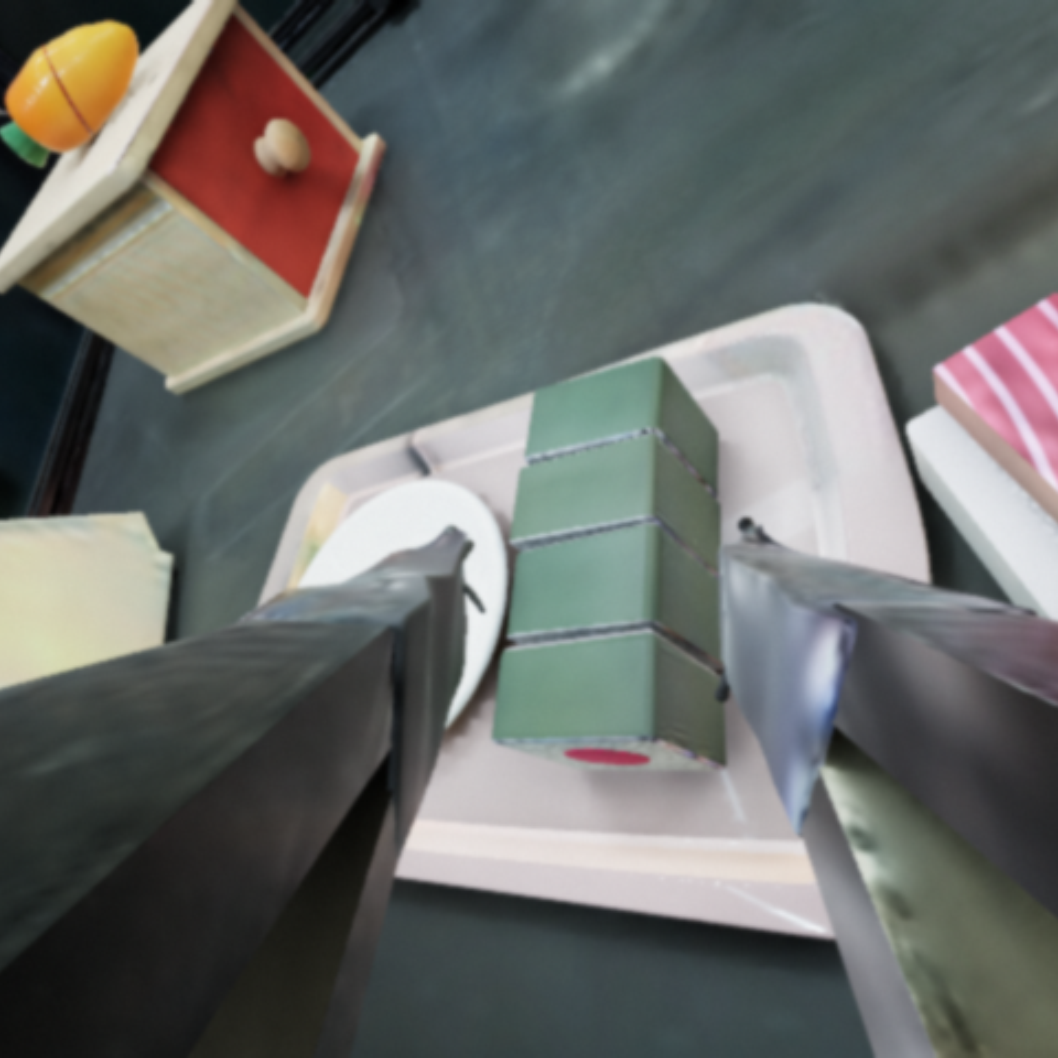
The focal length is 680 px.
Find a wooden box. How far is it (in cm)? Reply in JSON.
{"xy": [208, 285], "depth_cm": 34.6}
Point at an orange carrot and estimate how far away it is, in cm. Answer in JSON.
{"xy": [34, 135], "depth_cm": 33.0}
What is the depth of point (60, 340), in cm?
56.4
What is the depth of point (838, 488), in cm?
15.0
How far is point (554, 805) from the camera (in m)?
0.17
